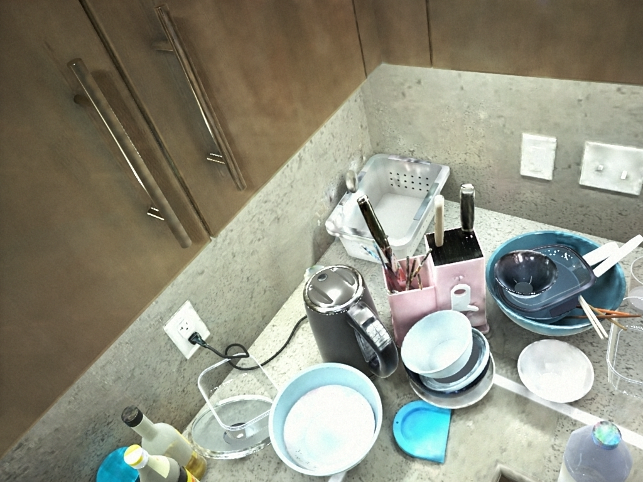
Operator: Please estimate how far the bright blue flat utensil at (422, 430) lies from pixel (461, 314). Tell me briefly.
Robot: Approximately 23.6 cm.
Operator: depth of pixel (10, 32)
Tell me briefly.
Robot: That's 36.6 cm.
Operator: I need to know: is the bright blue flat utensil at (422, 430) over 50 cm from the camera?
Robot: Yep.
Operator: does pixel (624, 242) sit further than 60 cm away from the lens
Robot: Yep.
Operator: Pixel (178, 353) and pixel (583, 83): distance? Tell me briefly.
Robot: About 96.6 cm, straight-line.
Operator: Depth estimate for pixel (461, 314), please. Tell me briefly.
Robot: 97.2 cm or so.
